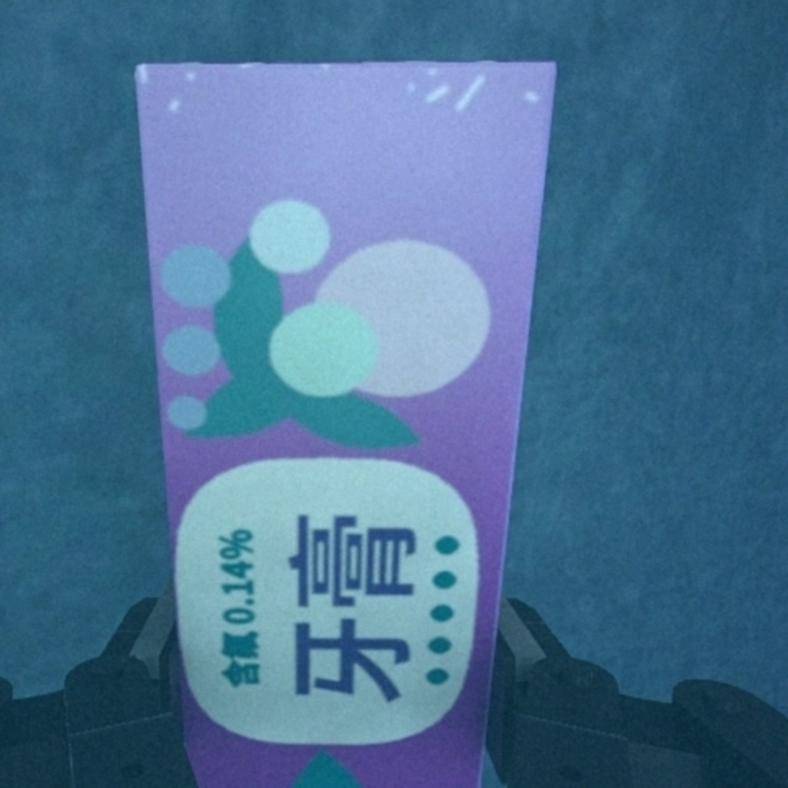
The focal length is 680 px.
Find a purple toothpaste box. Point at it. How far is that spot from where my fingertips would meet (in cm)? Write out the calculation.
Where the fingertips would meet: pixel (330, 624), depth ≈ 14.3 cm
Purple toothpaste box: pixel (309, 430), depth ≈ 10.0 cm
Ahead = object depth − fingertip depth = 10.0 − 14.3 = -4.3 cm
Right of the fingertips ≈ -0.5 cm
Down from the fingertips ≈ -4.3 cm
Straight-line distance = √(ahead² + right² + down²) = √((-4.3)² + (-0.5)² + (-4.3)²) = 6.1 cm
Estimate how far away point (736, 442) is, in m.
0.453
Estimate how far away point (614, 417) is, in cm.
40.8
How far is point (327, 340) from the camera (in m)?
0.096
